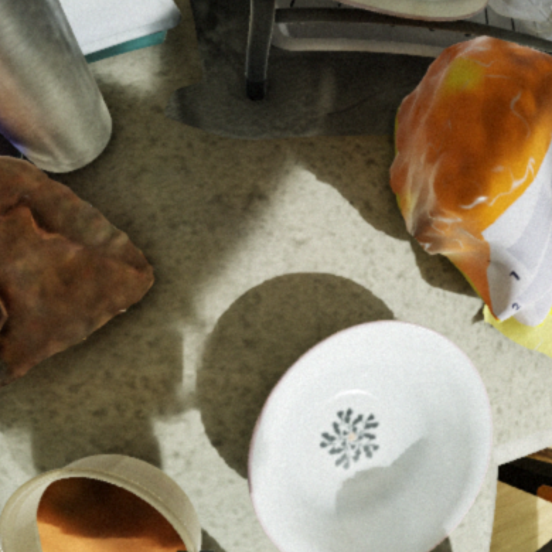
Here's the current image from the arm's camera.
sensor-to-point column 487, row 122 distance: 0.166 m.
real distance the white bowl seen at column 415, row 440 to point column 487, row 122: 0.199 m.
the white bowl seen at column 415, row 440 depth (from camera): 0.244 m.
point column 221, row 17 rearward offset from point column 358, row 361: 0.060 m.
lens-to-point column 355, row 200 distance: 0.284 m.
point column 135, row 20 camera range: 0.263 m.
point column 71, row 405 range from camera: 0.229 m.
